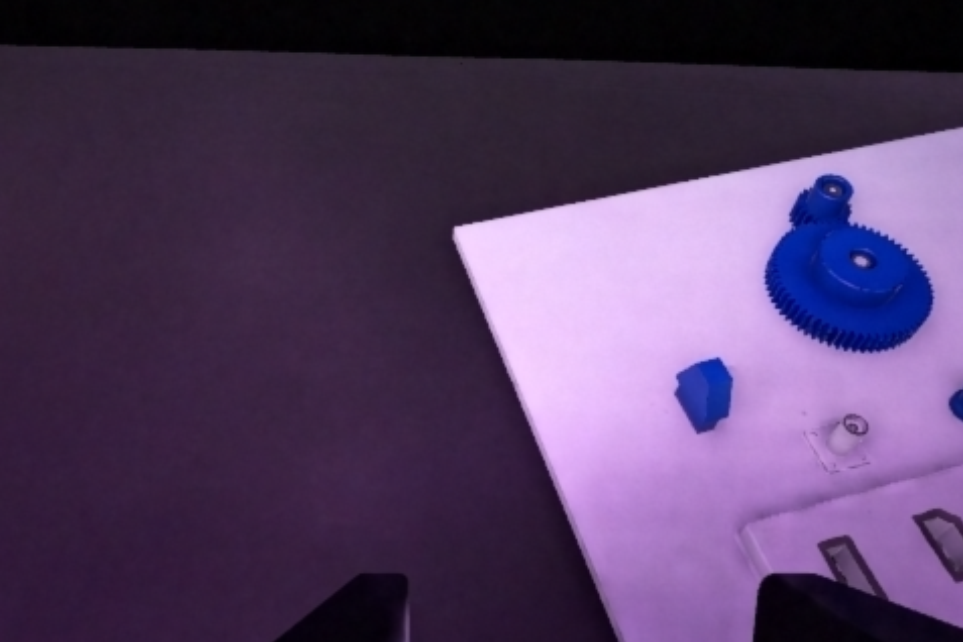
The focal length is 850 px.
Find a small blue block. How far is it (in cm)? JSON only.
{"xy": [693, 392], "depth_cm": 30.0}
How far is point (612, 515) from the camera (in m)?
0.288
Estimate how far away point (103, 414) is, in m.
0.317
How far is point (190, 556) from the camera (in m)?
0.285
